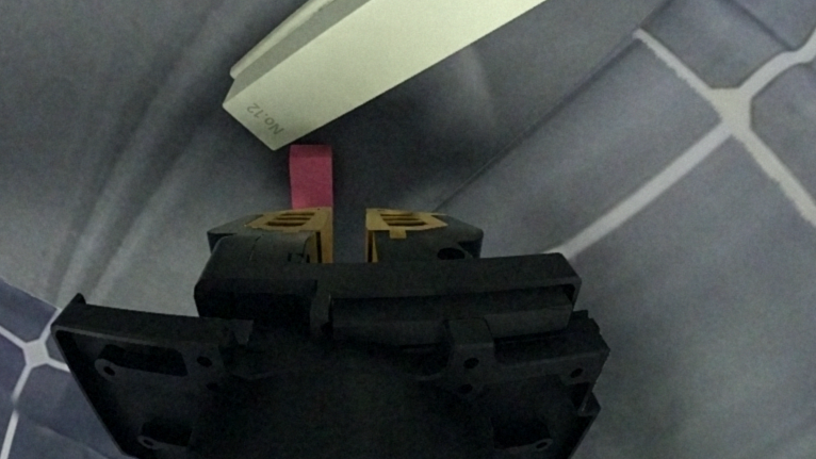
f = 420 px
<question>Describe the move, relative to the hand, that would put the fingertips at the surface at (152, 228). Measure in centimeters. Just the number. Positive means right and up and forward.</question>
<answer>[-11.8, -3.6, +6.0]</answer>
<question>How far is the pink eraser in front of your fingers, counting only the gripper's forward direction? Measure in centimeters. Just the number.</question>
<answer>3.6</answer>
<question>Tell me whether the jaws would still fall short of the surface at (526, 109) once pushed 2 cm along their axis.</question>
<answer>Yes</answer>
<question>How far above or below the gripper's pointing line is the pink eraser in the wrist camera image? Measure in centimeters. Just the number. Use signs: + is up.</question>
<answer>+1.3</answer>
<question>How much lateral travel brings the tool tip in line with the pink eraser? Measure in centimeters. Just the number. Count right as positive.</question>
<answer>-1.4</answer>
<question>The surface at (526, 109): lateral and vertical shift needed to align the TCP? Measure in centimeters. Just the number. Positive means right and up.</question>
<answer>[+8.2, +3.8]</answer>
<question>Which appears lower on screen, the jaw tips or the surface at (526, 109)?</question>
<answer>The jaw tips</answer>
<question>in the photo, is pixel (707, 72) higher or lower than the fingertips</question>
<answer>Higher</answer>
